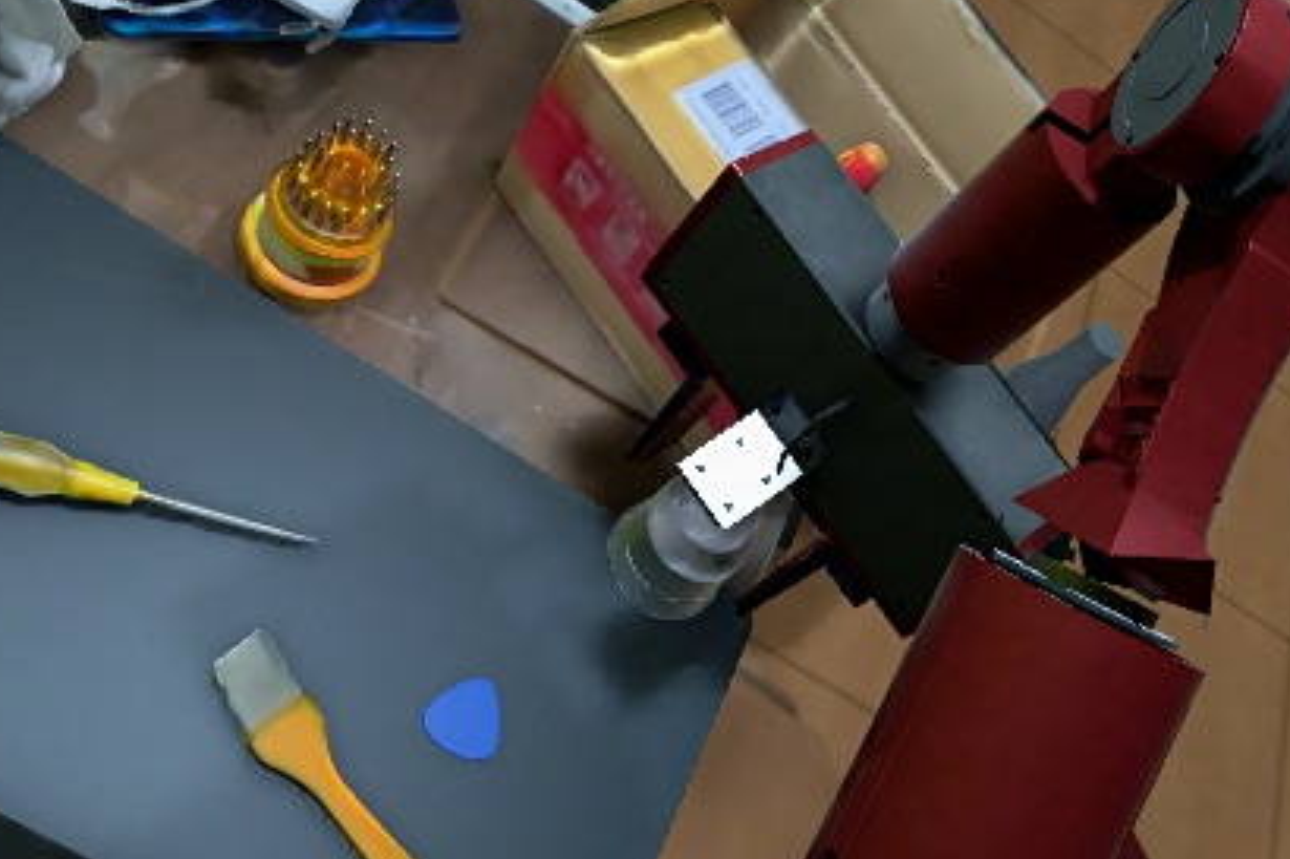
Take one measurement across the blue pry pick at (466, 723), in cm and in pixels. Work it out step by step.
True size ≈ 2.8 cm
Opposite edges: (442, 748), (496, 694)
Apparent size = sqrt((496 - 442)^2 + (748 - 694)^2) = 76 px
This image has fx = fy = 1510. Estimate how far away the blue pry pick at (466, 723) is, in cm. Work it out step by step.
Distance from the camera = focal length * true size / apparent size = 1510 * 2.8 / 76 = 55.6 cm
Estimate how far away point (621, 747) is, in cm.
57.7
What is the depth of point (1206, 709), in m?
1.75
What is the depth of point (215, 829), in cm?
49.0
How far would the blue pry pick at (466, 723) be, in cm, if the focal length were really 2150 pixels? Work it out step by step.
Distance from the camera = focal length * true size / apparent size = 2150 * 2.8 / 76 = 79.2 cm
